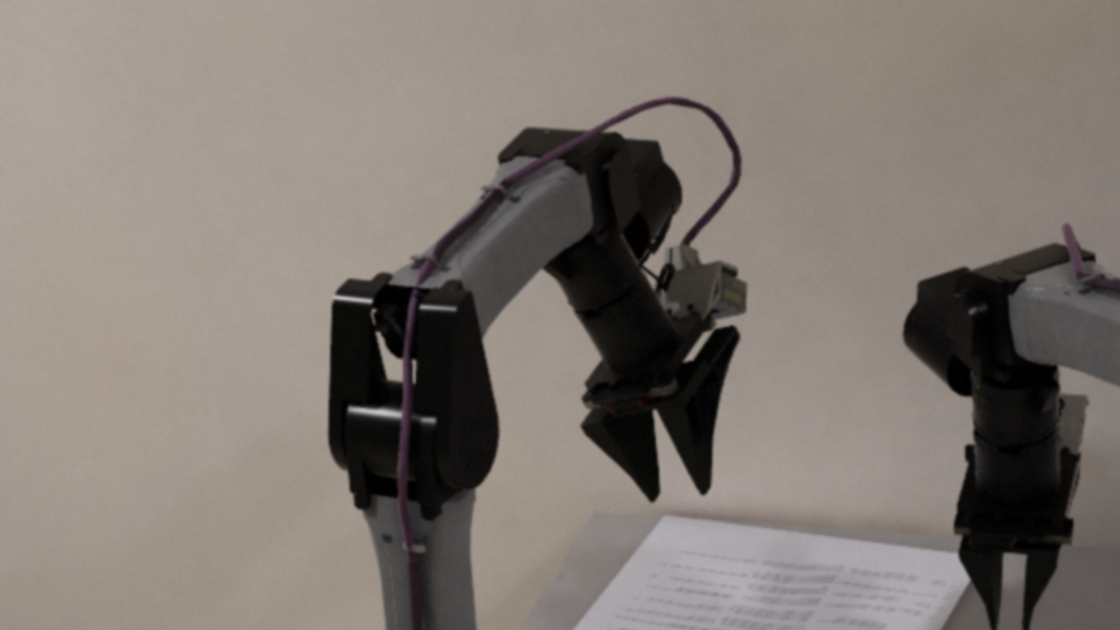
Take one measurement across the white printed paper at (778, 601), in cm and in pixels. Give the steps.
Physical size ≈ 28.8 cm
Edges: (617, 575), (941, 628)
Size in pixels = √((941 - 617)² + (628 - 575)²) = 328 px
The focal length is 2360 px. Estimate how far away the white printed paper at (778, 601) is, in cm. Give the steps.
Depth = focal length · physical size / size in pixels = 2360 · 28.8 / 328 = 207.2 cm
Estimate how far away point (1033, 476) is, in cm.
160.7
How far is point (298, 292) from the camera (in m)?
2.126
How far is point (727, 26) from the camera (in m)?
1.835
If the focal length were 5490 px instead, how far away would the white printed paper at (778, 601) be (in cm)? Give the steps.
Depth = focal length · physical size / size in pixels = 5490 · 28.8 / 328 = 482.0 cm
